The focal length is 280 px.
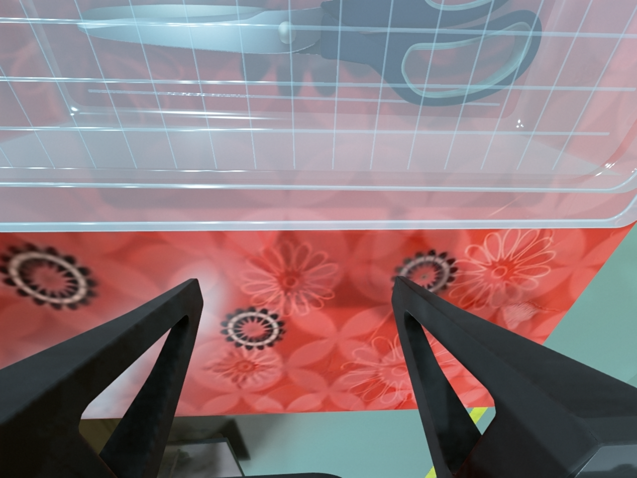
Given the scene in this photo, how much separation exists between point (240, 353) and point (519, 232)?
25.6 centimetres

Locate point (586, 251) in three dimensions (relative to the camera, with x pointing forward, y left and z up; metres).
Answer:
(0.220, -0.213, -0.010)

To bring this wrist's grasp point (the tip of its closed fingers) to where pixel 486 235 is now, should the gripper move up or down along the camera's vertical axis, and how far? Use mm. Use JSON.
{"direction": "up", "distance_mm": 23}

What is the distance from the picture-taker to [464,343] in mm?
70

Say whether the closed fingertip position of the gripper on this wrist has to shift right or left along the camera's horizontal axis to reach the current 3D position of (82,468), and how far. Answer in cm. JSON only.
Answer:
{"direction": "left", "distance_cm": 4.0}

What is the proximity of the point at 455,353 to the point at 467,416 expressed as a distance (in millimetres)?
31

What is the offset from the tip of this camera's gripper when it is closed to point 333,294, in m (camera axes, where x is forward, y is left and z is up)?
(0.111, -0.021, -0.024)

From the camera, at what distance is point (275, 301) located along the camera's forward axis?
22.9cm

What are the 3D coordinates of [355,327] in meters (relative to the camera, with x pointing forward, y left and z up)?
(0.251, -0.033, -0.080)

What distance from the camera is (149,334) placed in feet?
0.254

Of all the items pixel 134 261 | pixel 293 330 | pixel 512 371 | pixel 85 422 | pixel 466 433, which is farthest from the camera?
pixel 85 422

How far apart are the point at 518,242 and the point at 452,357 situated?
14.0cm

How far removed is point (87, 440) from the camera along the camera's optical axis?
0.844m

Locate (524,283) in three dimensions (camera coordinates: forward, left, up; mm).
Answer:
(235, -174, -37)

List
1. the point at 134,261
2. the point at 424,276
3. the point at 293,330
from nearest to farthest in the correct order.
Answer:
1. the point at 134,261
2. the point at 424,276
3. the point at 293,330

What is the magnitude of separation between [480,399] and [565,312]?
0.150 meters

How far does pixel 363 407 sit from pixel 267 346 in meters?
0.156

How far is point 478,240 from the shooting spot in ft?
0.683

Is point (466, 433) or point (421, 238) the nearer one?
point (466, 433)

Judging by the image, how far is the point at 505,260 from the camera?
22.0cm

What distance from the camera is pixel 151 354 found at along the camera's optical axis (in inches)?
10.00

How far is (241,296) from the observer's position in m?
0.223

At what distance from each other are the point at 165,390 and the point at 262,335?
0.165 metres

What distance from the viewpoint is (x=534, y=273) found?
0.229 metres

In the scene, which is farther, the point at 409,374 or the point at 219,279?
the point at 219,279

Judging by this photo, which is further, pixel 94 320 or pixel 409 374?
pixel 94 320

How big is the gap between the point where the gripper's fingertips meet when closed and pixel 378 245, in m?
0.104
